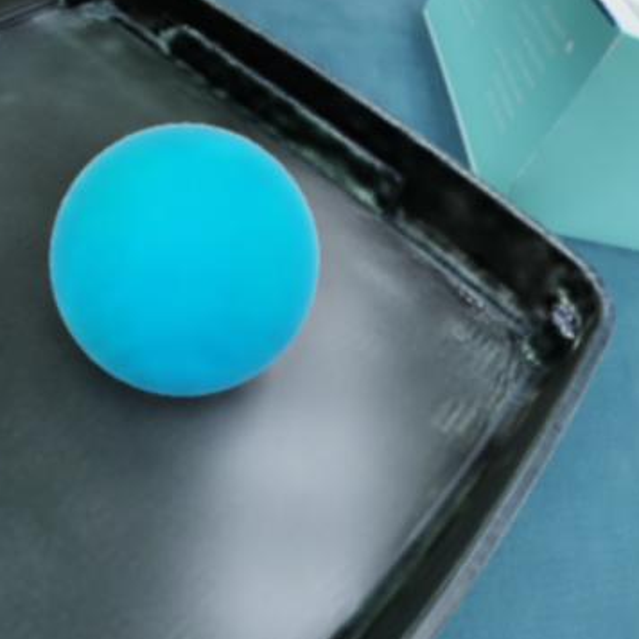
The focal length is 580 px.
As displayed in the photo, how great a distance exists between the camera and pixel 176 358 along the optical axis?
0.114 metres

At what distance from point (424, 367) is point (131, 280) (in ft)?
0.328

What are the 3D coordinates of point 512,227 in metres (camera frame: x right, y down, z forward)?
(0.060, -0.029, 0.173)

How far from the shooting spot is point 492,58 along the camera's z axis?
0.719 feet

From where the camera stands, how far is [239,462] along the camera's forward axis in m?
0.148

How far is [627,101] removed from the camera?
0.536 feet

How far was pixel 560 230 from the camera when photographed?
0.226m

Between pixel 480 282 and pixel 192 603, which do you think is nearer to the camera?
pixel 192 603

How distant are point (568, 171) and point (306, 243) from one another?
123 millimetres

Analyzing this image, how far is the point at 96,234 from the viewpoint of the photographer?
0.351ft

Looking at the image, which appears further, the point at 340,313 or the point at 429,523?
the point at 340,313

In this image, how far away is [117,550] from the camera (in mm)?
129

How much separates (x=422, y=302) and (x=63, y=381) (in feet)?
0.374

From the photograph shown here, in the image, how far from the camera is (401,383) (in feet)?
0.563

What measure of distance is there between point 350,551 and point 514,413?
6.8 cm

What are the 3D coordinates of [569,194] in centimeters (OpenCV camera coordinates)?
(9.7, -4.7, 20.6)
